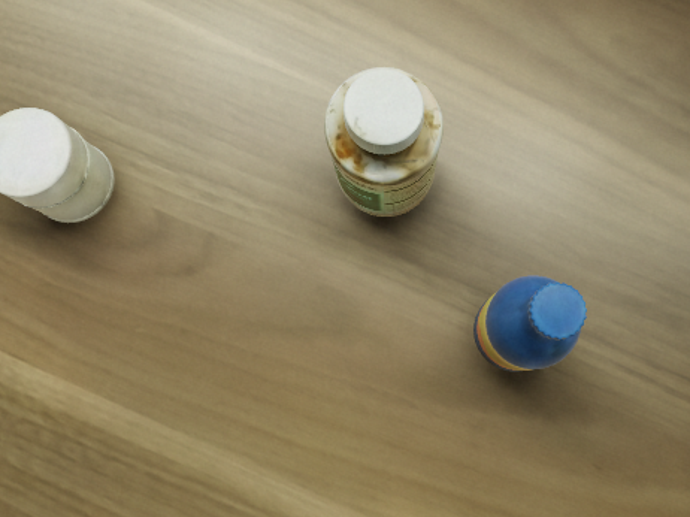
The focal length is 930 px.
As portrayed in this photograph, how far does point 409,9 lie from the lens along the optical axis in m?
0.403

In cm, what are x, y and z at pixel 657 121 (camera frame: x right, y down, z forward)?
(13.7, -5.9, 39.0)

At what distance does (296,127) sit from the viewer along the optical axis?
0.399m

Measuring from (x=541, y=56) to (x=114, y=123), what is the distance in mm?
187

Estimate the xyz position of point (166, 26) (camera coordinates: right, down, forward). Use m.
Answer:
(-0.078, -0.102, 0.408)

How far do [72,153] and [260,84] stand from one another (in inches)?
3.54

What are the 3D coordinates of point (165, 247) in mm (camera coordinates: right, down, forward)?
(-74, -5, 395)

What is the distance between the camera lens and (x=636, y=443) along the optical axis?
37.4 cm

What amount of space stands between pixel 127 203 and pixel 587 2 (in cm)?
21.8

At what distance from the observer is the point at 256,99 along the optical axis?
0.401 m

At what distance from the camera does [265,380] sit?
1.265ft

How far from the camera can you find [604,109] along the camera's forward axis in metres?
0.392

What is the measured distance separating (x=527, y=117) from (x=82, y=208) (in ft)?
0.617

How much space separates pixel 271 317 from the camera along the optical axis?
38.9cm

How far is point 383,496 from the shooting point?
377 mm

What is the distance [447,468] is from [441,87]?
159mm

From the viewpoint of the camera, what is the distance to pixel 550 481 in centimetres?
37.4

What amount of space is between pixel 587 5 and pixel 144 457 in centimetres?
26.7
